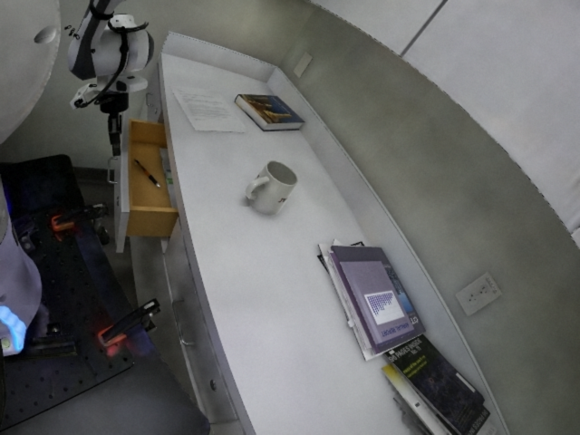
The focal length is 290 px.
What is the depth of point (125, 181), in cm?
60.7
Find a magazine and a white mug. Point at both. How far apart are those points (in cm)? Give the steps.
Magazine: pixel (352, 310), depth ≈ 63.2 cm
White mug: pixel (269, 181), depth ≈ 66.5 cm
Gap in the image plane ≈ 35.0 cm
Depth gap = 66.5 - 63.2 = 3.3 cm
Total distance = √(gap in the image plane² + depth gap²) = √(35.0² + 3.3²) = 35.2 cm
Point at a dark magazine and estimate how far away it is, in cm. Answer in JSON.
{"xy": [441, 374], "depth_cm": 59.2}
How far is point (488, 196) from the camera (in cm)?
63.4
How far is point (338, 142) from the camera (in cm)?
104.8
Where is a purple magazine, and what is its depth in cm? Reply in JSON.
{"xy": [381, 301], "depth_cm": 69.3}
